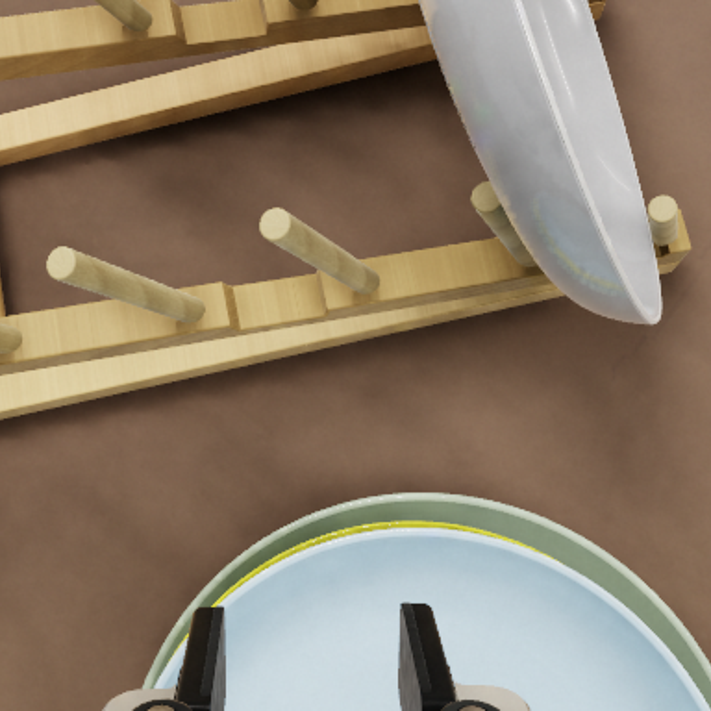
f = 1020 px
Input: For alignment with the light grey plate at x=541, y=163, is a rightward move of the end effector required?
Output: Yes.
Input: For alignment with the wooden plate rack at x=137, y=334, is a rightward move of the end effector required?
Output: No.
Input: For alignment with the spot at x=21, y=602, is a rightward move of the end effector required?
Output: No.
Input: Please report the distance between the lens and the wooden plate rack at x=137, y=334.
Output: 12.4 in.
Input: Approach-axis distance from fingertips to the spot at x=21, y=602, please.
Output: 5.9 in.
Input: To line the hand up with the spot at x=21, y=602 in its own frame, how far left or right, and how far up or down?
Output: Left: 4.1 in and down: 2.7 in.
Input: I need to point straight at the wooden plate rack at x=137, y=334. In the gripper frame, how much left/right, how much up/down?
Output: Left: 2.0 in and up: 1.6 in.
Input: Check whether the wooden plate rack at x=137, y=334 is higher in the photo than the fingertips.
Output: Yes.
